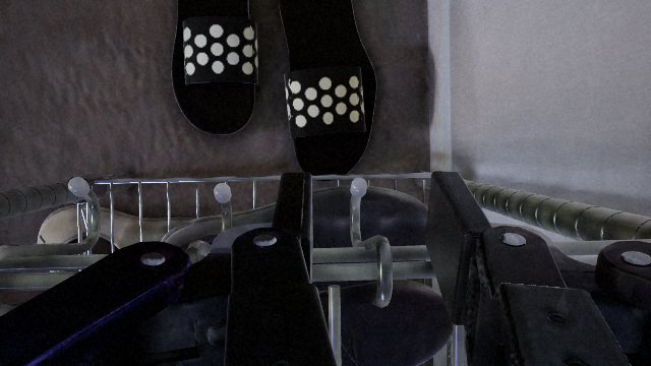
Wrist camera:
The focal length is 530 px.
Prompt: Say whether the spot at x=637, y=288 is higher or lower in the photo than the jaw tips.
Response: The spot at x=637, y=288 is lower in the photo.

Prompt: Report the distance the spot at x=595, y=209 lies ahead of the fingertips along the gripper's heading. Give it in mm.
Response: Estimated 129 mm.

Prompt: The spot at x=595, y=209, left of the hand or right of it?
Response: The answer is right.

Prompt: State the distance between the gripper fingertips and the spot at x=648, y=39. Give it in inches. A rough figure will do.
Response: Something like 9 in.

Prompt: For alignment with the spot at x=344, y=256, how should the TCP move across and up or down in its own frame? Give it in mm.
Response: Go 6 mm left and 20 mm down.

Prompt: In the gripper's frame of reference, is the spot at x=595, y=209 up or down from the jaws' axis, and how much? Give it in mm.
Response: Go 54 mm down.

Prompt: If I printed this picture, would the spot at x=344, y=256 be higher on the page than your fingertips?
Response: Nope.

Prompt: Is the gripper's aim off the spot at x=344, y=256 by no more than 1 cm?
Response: nope

